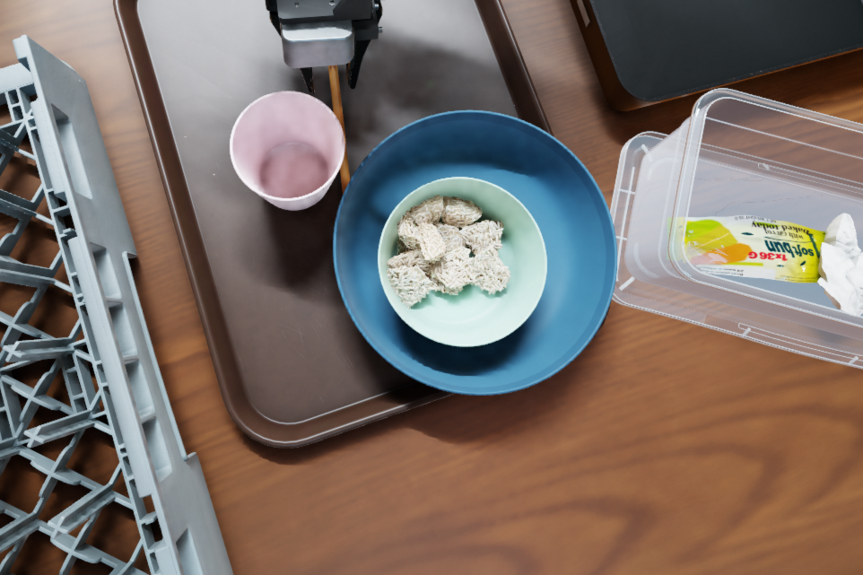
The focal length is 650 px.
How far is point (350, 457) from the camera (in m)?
0.477
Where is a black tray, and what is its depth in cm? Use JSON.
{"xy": [736, 5], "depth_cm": 55.6}
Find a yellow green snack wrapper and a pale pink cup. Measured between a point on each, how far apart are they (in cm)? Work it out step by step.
Yellow green snack wrapper: pixel (792, 259), depth ≈ 49.9 cm
Pale pink cup: pixel (279, 168), depth ≈ 50.7 cm
Gap across the image ≈ 40.4 cm
Depth gap = 50.7 - 49.9 = 0.8 cm
Distance = sqrt(gap across the image^2 + depth gap^2) = sqrt(40.4^2 + 0.8^2) = 40.4 cm
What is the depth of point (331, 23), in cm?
36.8
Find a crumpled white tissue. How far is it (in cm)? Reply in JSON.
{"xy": [850, 268], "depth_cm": 47.6}
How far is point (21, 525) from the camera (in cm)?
42.3
